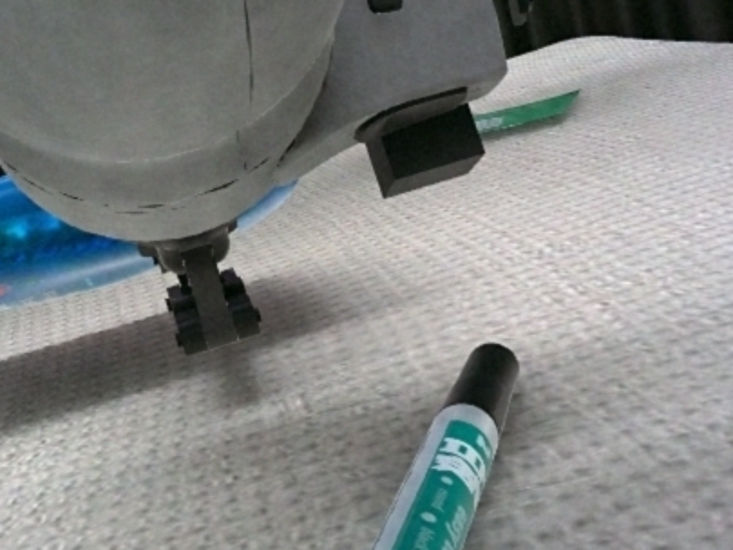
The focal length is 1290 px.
Is the distance from the camera to the green flat packet at 556,104 smaller than the distance from the camera to the black marker cap at 482,373? Answer yes or no.
=> no
Is the distance from the camera to the spot at 169,223 smaller than the distance from the camera to the spot at 114,9? Answer yes or no.
=> no
Is the distance from the camera to the spot at 455,483 smaller than the distance from the camera to the spot at 161,245? Answer yes or no.
=> yes
Is the distance from the camera to the spot at 158,17 smaller than the distance from the camera to the spot at 134,134? Answer yes or no.
=> yes
What's the z-distance of the spot at 473,512 from the camera?
=> 27.3 centimetres
